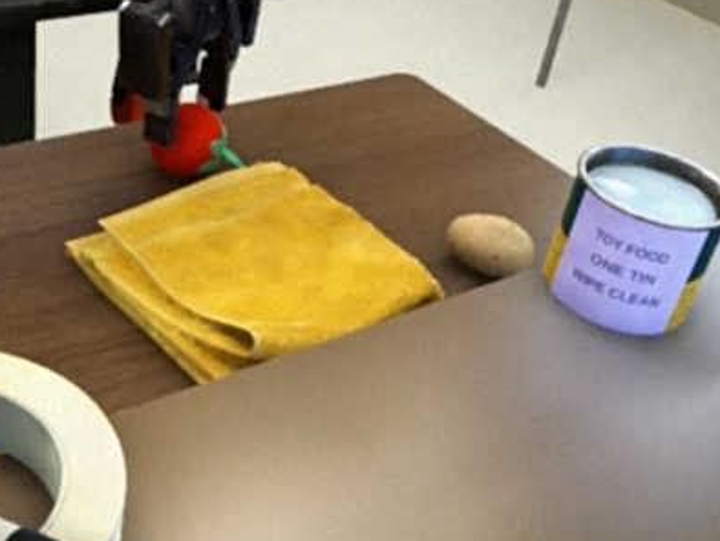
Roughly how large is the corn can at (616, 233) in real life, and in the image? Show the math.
True span ≈ 6.1 cm
Opposite edges: (563, 215), (708, 264)
Apparent span = √((708 - 563)² + (264 - 215)²) = 153 px
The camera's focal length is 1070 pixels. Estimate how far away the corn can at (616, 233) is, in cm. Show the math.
Distance = focal length × true span / apparent span = 1070 × 6.1 / 153 = 42.7 cm
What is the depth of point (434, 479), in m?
0.36
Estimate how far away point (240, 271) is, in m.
0.64
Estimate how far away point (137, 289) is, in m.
0.62
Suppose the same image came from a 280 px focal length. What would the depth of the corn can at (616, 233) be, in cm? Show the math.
Distance = focal length × true span / apparent span = 280 × 6.1 / 153 = 11.2 cm
